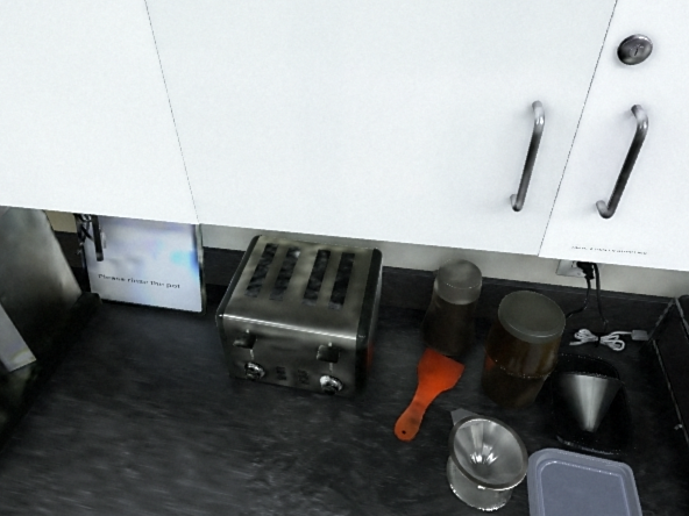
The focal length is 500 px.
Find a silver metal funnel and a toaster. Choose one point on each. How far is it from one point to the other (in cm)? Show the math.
Silver metal funnel: pixel (596, 389), depth ≈ 82.6 cm
Toaster: pixel (283, 312), depth ≈ 86.0 cm
Gap across the image ≈ 52.9 cm
Depth gap = 86.0 - 82.6 = 3.4 cm
Distance = √(gap across the image² + depth gap²) = √(52.9² + 3.4²) = 53.0 cm
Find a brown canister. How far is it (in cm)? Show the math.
Position in the image: (519, 346)
Opposite edges: (514, 376), (535, 293)
Span in the image = √((535 - 514)² + (376 - 293)²) = 86 px
Physical span ≈ 14.0 cm
Distance from the camera = focal length × physical span / span in the image = 500 × 14.0 / 86 = 81.4 cm
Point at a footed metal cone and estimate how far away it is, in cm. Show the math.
Position in the image: (498, 468)
Opposite edges: (449, 457), (528, 463)
Span in the image = √((528 - 449)² + (463 - 457)²) = 79 px
Physical span ≈ 11.2 cm
Distance from the camera = focal length × physical span / span in the image = 500 × 11.2 / 79 = 70.9 cm
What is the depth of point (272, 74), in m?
0.486
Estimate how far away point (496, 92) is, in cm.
44.9
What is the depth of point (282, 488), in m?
0.811
